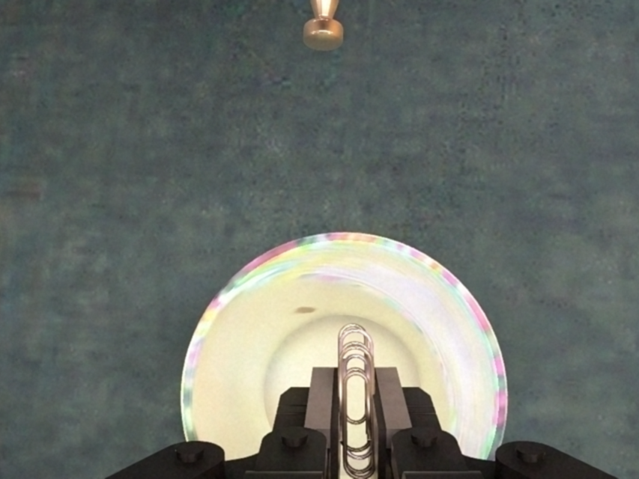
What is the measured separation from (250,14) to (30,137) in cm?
9.4

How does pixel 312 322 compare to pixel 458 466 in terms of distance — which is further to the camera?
pixel 312 322

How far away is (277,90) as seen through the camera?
0.979 ft

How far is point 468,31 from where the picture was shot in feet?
0.988

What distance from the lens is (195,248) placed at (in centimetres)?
28.7

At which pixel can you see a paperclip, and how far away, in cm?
(342,414), 16.7 cm

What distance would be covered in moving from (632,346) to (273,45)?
0.171 meters

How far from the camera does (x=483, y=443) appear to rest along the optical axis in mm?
190

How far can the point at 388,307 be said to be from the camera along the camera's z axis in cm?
24.7

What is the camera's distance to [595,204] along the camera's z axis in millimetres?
286

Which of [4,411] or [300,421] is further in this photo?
[4,411]

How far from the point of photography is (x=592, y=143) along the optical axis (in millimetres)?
291

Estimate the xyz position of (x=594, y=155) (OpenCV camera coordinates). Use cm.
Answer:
(10.1, -3.1, 29.0)

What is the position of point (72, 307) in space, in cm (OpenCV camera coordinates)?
(-8.7, 2.4, 28.4)

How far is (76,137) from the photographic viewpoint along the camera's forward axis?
0.973 feet

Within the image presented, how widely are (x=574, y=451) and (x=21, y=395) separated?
0.627 ft

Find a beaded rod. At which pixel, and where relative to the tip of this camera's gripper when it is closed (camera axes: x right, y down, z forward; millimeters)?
(325, 34), offset (-6, -98, 38)

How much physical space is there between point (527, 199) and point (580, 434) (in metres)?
0.084
